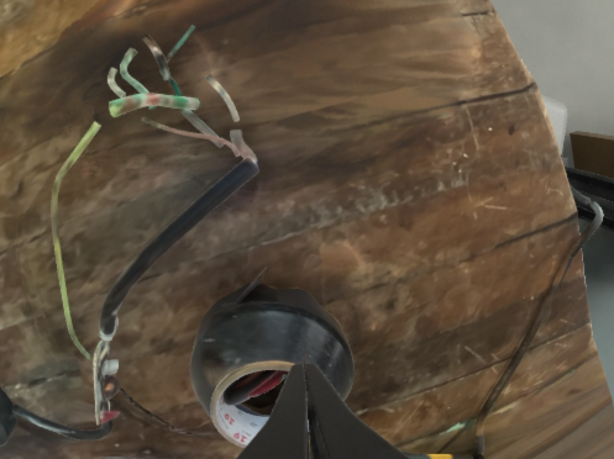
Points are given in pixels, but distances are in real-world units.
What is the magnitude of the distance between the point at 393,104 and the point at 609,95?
1500 millimetres

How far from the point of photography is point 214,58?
15.8 cm

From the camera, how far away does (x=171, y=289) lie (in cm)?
18.5

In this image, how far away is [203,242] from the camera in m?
0.180

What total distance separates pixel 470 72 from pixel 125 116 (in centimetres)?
16.4

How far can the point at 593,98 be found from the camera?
1096 mm

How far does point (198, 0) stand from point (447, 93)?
12.3cm

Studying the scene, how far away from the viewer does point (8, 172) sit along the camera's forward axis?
15.8 centimetres

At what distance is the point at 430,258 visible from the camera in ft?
0.641

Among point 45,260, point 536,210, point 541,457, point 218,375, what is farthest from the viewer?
point 541,457

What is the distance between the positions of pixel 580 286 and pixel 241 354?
21.8 cm

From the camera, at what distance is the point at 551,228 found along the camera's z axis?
0.199 m

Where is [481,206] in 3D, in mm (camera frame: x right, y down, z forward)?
(91, -13, 191)

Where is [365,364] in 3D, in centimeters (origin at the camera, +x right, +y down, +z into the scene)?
(3.3, 7.6, 21.0)

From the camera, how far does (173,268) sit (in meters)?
0.182

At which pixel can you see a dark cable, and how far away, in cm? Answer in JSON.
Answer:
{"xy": [544, 312], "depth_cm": 20.9}

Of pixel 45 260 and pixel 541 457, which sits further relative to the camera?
pixel 541 457

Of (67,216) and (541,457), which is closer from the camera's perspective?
(67,216)
